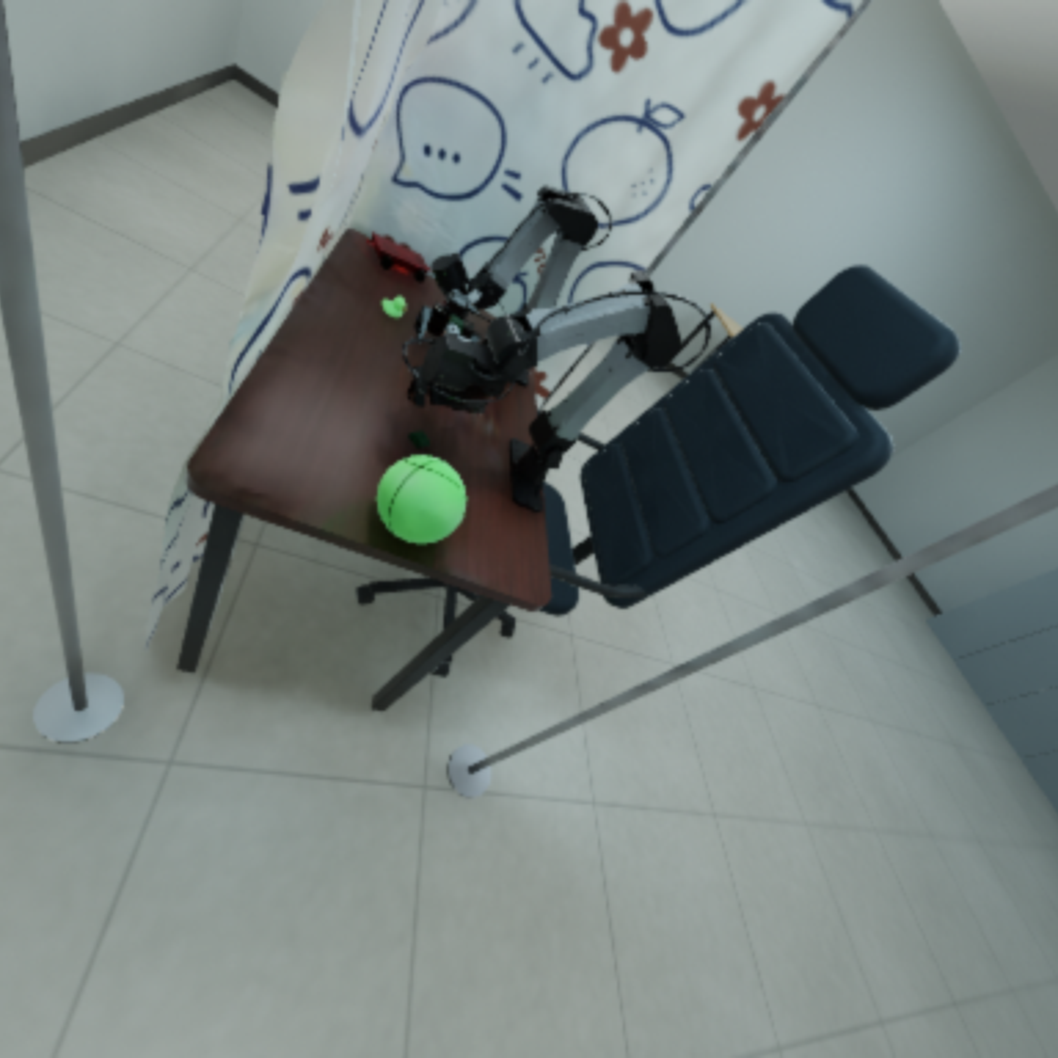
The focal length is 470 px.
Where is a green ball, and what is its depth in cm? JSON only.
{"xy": [431, 511], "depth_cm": 66.1}
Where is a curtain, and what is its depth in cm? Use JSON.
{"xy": [309, 172], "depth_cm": 49.1}
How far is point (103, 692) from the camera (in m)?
1.00
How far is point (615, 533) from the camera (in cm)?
127.5
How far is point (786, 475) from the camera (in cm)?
94.3
